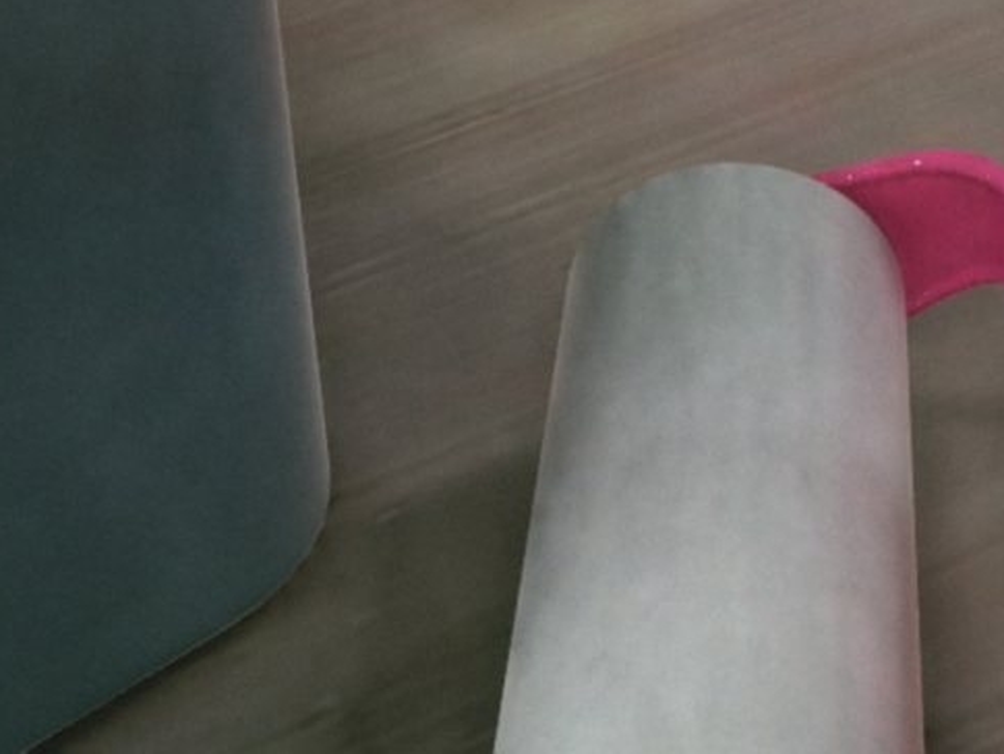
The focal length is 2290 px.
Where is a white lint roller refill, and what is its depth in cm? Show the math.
Position in the image: (764, 334)
Opposite edges: (540, 457), (910, 457)
Span in the image = 910 − 540 = 370 px
True span ≈ 4.1 cm
Depth = focal length × true span / span in the image = 2290 × 4.1 / 370 = 25.4 cm
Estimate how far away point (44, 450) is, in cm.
25.1
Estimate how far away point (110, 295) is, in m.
0.25
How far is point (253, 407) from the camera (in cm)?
27.1
